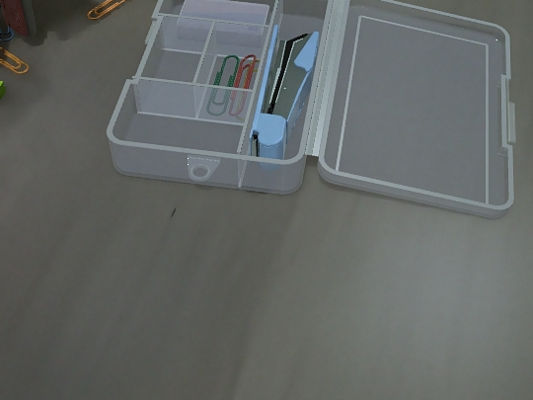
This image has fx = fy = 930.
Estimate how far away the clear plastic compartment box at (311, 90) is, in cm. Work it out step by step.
True span ≈ 20.2 cm
Opposite edges: (137, 69), (515, 115)
Span in pixels = √((515 − 137)² + (115 − 69)²) = 381 px
Depth = focal length × true span ÷ span in pixels = 930 × 20.2 ÷ 381 = 49.3 cm
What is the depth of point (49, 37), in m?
0.54
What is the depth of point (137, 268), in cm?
42.7
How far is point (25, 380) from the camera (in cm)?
38.6
